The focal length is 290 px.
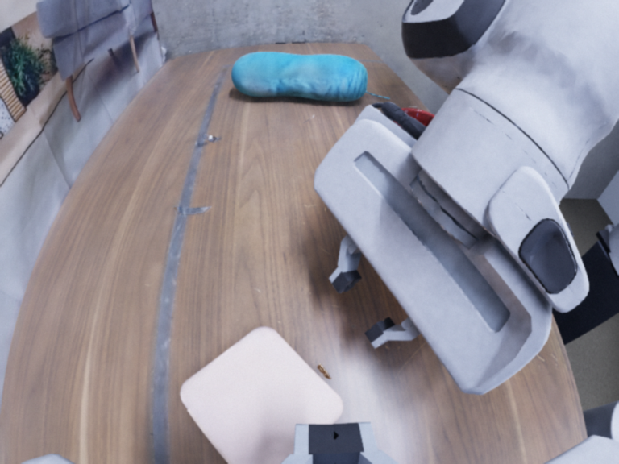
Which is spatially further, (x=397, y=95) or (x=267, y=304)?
(x=397, y=95)

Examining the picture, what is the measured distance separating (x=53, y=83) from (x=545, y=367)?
81.9 cm

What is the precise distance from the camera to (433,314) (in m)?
0.15

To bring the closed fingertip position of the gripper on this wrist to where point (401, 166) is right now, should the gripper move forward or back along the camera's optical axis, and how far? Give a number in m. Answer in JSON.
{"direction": "forward", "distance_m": 0.071}

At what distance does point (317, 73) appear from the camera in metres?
0.48

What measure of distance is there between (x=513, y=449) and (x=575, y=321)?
409 mm

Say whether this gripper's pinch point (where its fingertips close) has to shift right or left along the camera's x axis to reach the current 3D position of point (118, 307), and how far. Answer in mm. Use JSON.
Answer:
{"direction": "left", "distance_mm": 230}

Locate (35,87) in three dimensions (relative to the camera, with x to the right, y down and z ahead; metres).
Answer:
(-0.424, -0.224, 0.253)

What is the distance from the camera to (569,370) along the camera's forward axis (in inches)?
8.45

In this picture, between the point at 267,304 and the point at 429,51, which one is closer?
the point at 429,51

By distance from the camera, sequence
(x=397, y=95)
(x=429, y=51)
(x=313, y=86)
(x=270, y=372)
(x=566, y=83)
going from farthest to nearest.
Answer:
(x=397, y=95), (x=313, y=86), (x=270, y=372), (x=429, y=51), (x=566, y=83)

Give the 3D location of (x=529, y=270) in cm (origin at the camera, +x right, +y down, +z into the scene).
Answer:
(10.0, 1.7, 10.1)

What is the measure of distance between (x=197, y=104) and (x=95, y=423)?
0.61m

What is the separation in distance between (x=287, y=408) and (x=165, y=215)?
0.29m

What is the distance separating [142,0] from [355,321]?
3.329 ft

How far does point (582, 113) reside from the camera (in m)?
0.08

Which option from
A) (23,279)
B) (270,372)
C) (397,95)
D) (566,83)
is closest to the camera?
(566,83)

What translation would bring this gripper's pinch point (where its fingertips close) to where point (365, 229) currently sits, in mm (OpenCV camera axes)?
(28, -82, 93)

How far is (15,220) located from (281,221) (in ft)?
1.32

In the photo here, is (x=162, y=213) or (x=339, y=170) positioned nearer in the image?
(x=339, y=170)

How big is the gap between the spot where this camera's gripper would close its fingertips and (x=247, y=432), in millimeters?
112

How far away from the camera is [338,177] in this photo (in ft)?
0.67

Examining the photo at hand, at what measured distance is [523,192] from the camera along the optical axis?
9.8 centimetres

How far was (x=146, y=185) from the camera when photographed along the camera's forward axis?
0.39 metres

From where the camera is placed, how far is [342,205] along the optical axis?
203mm

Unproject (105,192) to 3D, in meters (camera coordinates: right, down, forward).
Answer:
(-0.341, -0.067, 0.388)

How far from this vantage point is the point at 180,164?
424mm
